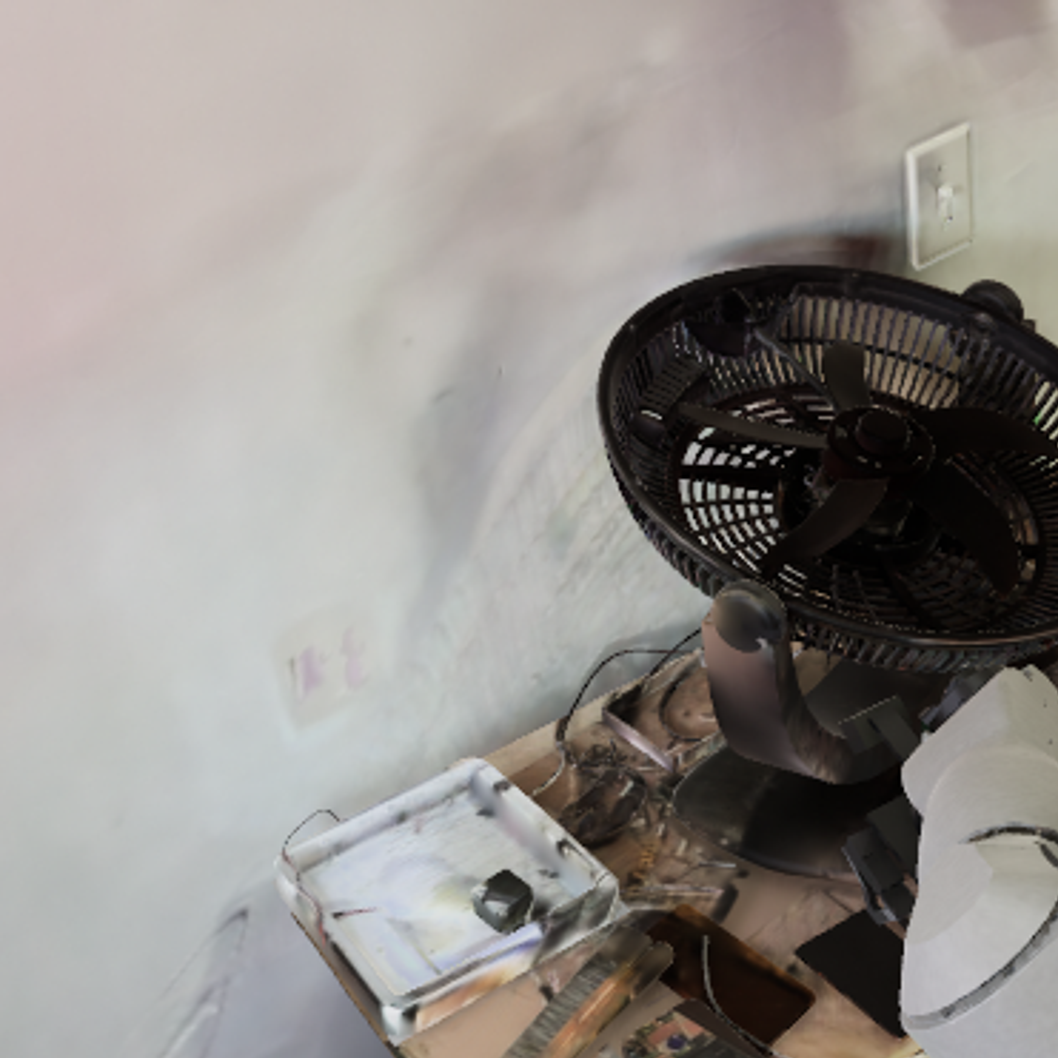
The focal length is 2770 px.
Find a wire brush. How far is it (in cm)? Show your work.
Location: (531, 1050)
Edges: (550, 1000), (593, 1041)
Apparent size = √((593 − 550)² + (1041 − 1000)²) = 59 px
Real size ≈ 4.5 cm
Depth = focal length × real size ÷ apparent size = 2770 × 4.5 ÷ 59 = 211.3 cm
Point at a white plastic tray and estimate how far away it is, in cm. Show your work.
Location: (414, 905)
Edges: (322, 951), (552, 819)
Apparent size = √((552 − 322)² + (951 − 819)²) = 265 px
Real size ≈ 21.8 cm
Depth = focal length × real size ÷ apparent size = 2770 × 21.8 ÷ 265 = 227.9 cm
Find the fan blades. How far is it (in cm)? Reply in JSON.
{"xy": [856, 511], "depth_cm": 214.2}
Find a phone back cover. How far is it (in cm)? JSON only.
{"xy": [759, 985], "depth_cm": 211.9}
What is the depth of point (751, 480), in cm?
225.2
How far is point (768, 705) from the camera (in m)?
2.058
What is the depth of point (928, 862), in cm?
153.8
